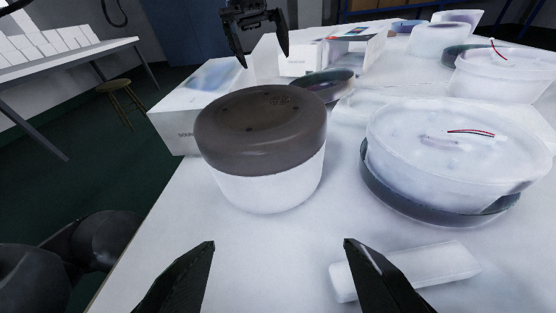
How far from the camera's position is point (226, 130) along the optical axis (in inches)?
8.13

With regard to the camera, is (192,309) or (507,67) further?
(507,67)

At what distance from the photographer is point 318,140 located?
204mm

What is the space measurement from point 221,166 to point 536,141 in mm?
337

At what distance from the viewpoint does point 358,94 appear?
0.448 metres

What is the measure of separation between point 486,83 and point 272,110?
469 millimetres

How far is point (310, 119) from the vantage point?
0.201 m

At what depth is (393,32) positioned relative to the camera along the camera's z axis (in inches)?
36.86

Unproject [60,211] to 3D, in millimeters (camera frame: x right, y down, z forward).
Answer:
(-1479, 372, 1255)

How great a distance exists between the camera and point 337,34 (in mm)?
653

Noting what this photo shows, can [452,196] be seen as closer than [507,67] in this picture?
Yes

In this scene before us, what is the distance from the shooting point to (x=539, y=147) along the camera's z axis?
0.192 metres

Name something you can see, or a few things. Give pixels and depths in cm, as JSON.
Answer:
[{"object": "dark brown disc", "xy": [252, 132], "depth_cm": 19.9}, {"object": "white cylinder shell", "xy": [304, 182], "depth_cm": 22.8}, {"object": "printed box", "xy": [339, 42], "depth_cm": 71.3}]

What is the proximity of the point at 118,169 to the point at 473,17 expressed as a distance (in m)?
2.351

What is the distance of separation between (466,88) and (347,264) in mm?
494

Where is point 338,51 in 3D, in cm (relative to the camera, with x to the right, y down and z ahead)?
(24.0, -41.9, 73.3)

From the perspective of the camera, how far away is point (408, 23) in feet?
3.485

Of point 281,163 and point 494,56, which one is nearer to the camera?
point 281,163
